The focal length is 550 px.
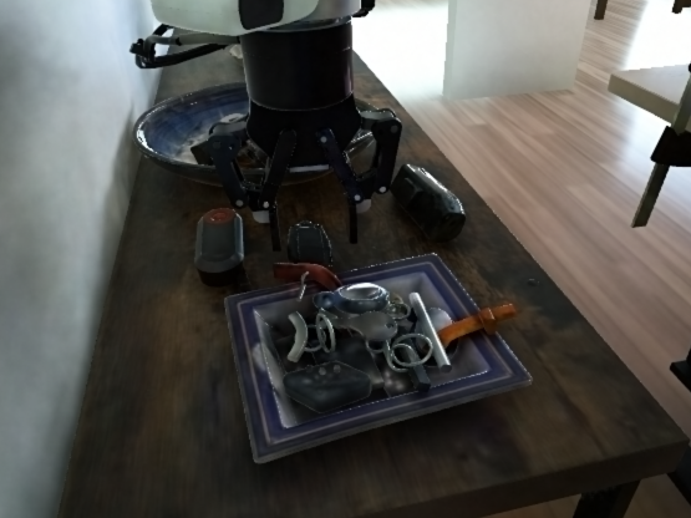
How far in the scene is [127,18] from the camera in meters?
0.721

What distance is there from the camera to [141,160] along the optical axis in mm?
657

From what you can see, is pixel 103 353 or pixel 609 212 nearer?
pixel 103 353

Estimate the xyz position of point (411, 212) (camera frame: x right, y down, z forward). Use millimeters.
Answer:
(62, -43, 508)

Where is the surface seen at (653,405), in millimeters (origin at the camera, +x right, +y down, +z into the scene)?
(188, 90, 331)

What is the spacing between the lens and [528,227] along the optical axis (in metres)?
1.899

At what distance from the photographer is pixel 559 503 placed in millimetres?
1064

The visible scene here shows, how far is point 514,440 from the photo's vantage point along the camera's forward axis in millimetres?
314

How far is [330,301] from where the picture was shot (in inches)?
13.78

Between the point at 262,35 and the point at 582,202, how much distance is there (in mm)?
1936

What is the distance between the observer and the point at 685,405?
4.090ft

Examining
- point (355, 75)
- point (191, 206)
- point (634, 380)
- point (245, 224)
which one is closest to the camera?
point (634, 380)

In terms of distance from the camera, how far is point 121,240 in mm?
509

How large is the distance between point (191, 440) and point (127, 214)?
299mm

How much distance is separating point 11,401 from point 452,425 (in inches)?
9.25

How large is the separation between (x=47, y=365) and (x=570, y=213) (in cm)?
193.5

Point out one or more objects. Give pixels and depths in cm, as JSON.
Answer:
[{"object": "black rounded block", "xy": [220, 226], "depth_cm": 47.7}]

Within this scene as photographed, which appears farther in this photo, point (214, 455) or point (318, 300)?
point (318, 300)
